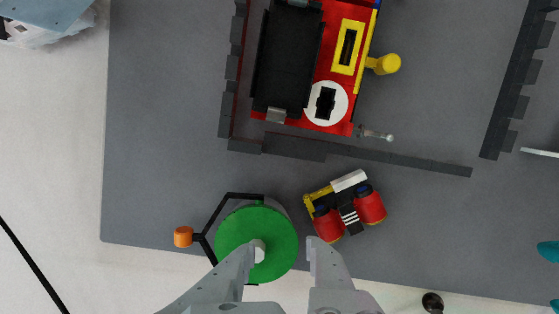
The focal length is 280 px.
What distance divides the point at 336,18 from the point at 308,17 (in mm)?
16

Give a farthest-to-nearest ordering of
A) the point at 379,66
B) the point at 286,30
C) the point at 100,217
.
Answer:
the point at 100,217, the point at 379,66, the point at 286,30

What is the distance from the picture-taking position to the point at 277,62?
164mm

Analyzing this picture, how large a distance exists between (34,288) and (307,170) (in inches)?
10.00

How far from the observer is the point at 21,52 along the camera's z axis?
0.664 feet

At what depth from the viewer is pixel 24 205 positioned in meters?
0.226

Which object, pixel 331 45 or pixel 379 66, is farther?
pixel 379 66

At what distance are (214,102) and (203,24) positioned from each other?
0.054 meters

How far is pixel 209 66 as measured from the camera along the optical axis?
0.204 meters

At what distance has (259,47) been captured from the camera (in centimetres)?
15.7

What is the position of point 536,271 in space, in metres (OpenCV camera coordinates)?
(0.221, 0.098, 0.241)

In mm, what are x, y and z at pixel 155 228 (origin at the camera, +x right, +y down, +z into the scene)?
(-101, 58, 230)

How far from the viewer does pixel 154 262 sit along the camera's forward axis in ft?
0.779

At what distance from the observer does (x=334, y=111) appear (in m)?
0.170

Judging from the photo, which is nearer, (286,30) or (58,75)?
(286,30)

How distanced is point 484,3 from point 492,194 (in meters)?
0.144

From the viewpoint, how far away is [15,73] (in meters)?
0.205
